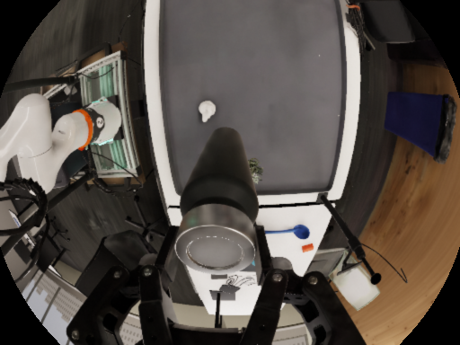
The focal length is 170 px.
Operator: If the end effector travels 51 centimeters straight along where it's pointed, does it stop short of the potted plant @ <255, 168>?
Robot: no
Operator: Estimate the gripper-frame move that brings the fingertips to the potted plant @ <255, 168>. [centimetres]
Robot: right by 8.1 centimeters, then down by 9.3 centimeters, then forward by 32.8 centimeters
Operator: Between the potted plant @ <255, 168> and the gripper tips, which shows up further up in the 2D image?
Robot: the potted plant @ <255, 168>
